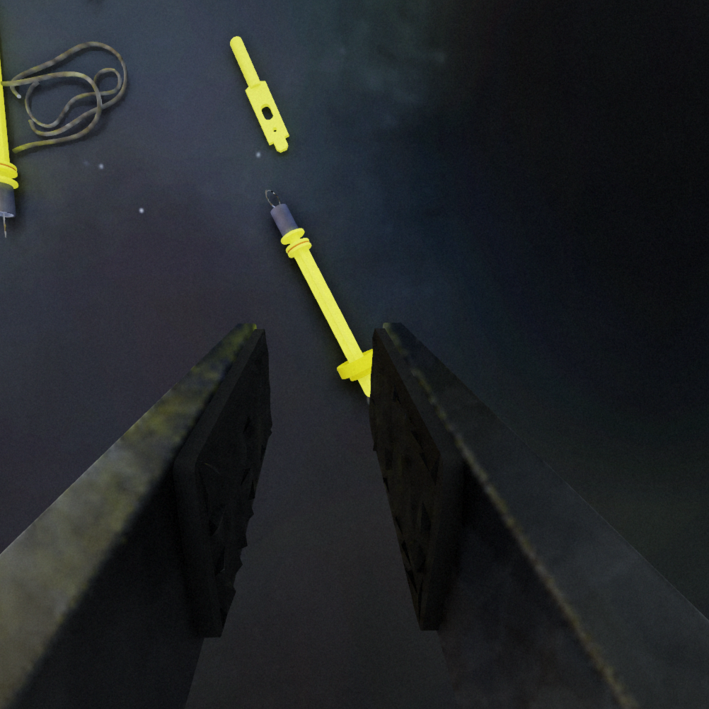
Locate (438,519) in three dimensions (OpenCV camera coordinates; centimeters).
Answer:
(0.8, 1.6, 3.5)

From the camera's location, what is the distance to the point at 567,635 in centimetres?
2.0

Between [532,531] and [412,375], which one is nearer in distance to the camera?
[532,531]

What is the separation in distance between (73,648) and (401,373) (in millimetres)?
42

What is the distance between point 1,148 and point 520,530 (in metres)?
0.253

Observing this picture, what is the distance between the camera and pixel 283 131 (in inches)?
6.77

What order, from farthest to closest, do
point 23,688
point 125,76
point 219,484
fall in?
point 125,76 > point 219,484 > point 23,688

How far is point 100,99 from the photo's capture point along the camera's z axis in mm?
158

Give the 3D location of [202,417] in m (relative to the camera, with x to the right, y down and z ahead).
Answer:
(-0.017, 0.007, 0.038)

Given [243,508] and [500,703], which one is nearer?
[500,703]

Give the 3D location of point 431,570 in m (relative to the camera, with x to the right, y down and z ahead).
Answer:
(0.007, 0.022, 0.038)

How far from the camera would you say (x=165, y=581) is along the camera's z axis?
0.030 m

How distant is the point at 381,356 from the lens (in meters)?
0.063

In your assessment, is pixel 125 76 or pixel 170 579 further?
pixel 125 76

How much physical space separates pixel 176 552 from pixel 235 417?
1.7cm

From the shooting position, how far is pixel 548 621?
0.072ft

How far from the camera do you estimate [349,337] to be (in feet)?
0.586

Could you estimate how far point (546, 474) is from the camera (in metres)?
0.031

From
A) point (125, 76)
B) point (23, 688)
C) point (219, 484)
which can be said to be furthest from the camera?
point (125, 76)

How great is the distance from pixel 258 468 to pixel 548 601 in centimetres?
4.8

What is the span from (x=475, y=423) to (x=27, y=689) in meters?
0.037

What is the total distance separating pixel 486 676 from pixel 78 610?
1.20 inches

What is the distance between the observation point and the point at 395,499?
0.175 feet
